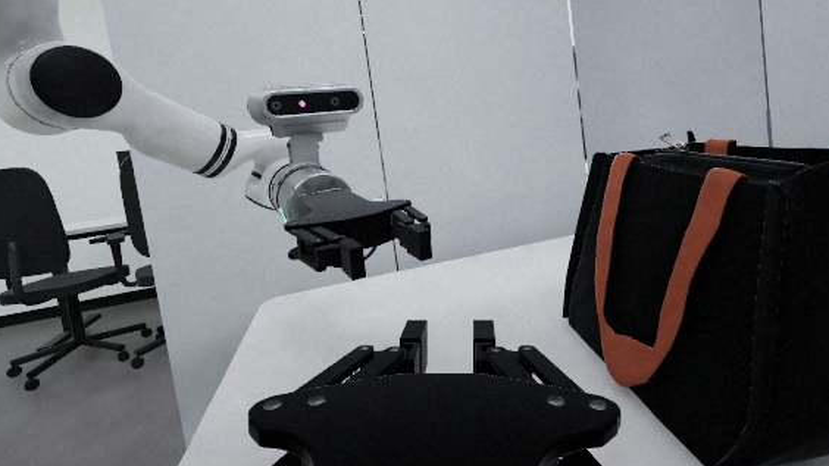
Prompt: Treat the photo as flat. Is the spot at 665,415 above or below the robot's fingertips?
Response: In the photo, the spot at 665,415 is below the robot's fingertips.

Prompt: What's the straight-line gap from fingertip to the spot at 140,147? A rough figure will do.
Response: Something like 15 inches.

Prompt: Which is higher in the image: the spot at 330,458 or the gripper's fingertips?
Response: In the image, the gripper's fingertips appear higher than the spot at 330,458.

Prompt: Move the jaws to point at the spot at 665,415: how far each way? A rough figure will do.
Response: 5 inches right and 4 inches down.

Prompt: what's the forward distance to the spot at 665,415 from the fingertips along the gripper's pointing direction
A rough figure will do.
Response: 5 inches in the pointing direction.

